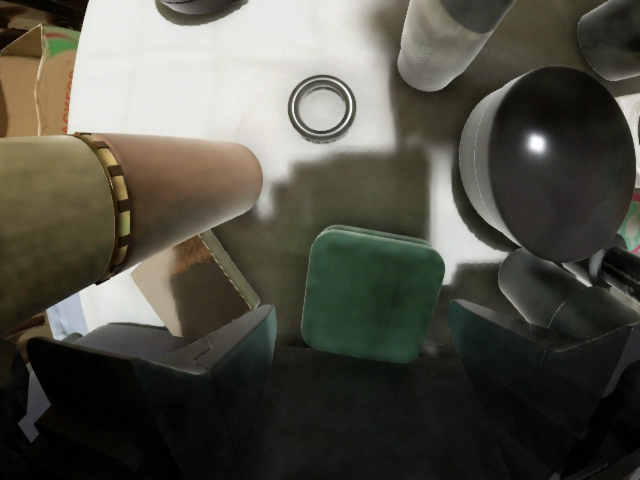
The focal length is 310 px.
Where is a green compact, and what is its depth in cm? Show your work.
Position in the image: (370, 295)
Endpoints: (306, 283), (435, 306)
Span in the image = √((435 - 306)² + (306 - 283)²) = 131 px
Actual span ≈ 5.2 cm
Depth = focal length × actual span / span in the image = 310 × 5.2 / 131 = 12.3 cm
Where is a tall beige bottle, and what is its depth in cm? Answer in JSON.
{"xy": [154, 204], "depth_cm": 5.9}
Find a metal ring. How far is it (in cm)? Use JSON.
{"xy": [335, 85], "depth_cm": 11.1}
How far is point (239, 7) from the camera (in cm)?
11.2
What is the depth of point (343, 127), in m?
0.12
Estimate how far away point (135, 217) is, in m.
0.05
